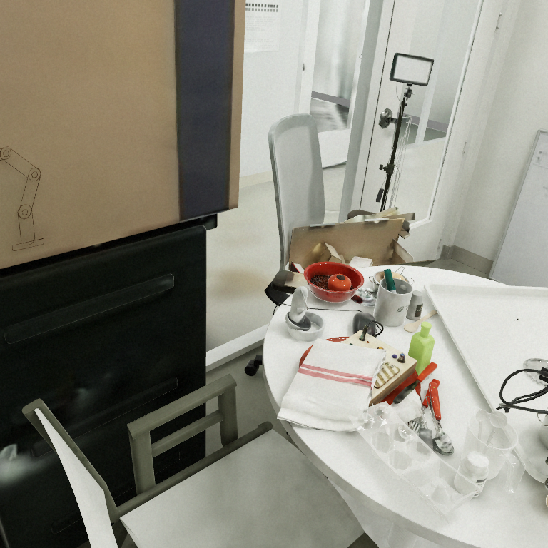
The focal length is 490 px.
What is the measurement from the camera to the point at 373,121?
214.3 centimetres

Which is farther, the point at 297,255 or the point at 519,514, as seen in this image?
the point at 297,255

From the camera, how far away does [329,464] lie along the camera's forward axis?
848mm

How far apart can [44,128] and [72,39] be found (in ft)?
0.536

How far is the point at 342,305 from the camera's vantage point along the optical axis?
1.296 m

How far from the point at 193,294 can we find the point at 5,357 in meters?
0.466

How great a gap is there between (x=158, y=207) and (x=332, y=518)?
0.814 meters

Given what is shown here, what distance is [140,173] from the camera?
1058mm

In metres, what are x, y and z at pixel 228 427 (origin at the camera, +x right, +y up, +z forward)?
(-0.117, -0.394, 1.253)

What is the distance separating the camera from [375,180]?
234.3 cm

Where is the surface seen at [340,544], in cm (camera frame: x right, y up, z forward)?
(14.3, -58.6, 105.6)

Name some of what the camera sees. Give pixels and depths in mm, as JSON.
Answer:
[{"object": "red bowl", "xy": [334, 267], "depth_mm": 1380}, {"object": "red-handled spoon", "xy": [442, 439], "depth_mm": 911}, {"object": "white red striped towel", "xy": [346, 382], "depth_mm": 931}, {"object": "small white bottle", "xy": [470, 475], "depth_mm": 785}, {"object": "clear plastic packaging", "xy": [384, 439], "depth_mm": 876}]

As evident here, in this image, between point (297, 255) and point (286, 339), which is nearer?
point (286, 339)

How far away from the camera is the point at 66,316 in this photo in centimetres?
106.2

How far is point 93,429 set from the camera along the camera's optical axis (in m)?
1.262

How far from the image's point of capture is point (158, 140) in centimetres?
105.5

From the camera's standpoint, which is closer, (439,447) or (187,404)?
(439,447)

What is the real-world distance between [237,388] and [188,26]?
1.433 meters
